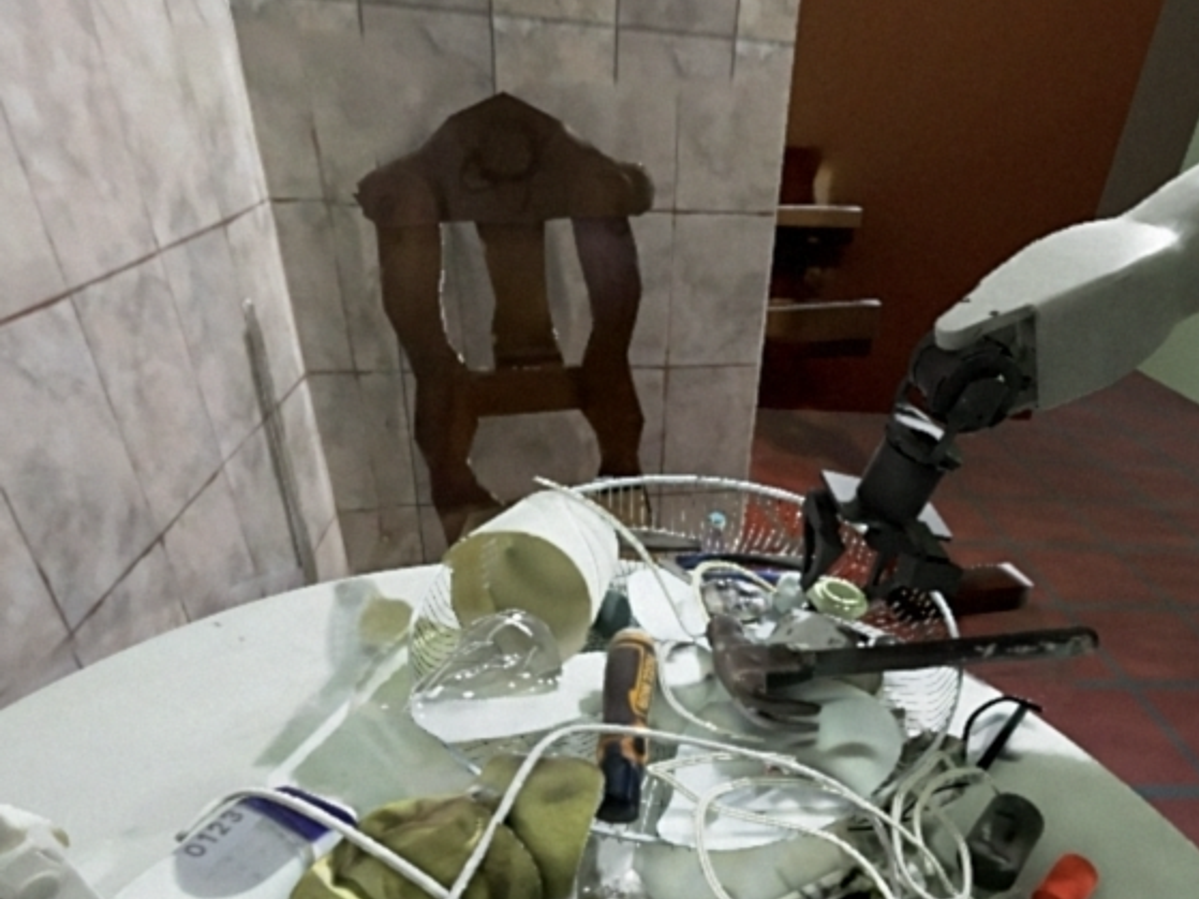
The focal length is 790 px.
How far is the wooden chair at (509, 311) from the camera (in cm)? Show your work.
Real size: about 41.6 cm
Edges: (399, 339), (641, 278)
Size in the image = sqrt((641 - 399)^2 + (339 - 278)^2) = 250 px
Distance from the camera = focal length * real size / size in the image = 790 * 41.6 / 250 = 131.5 cm
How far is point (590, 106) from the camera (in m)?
1.360
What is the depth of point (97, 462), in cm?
89.6
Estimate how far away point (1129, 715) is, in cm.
177.0
